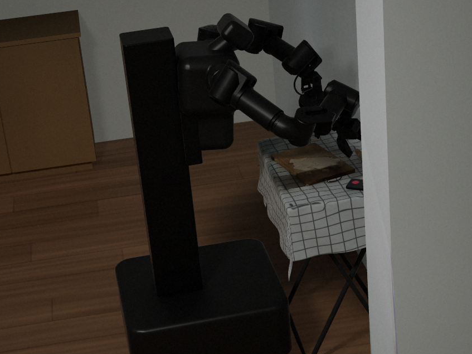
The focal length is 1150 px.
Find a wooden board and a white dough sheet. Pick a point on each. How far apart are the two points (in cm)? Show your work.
Wooden board: pixel (310, 180), depth ≈ 420.5 cm
White dough sheet: pixel (316, 161), depth ≈ 432.9 cm
Offset in the image plane ≈ 7.7 cm
Depth offset = 432.9 − 420.5 = 12.4 cm
Distance = √(offset in the image plane² + depth offset²) = √(7.7² + 12.4²) = 14.6 cm
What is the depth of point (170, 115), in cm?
408.9
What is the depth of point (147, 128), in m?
4.095
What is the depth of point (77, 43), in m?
6.001
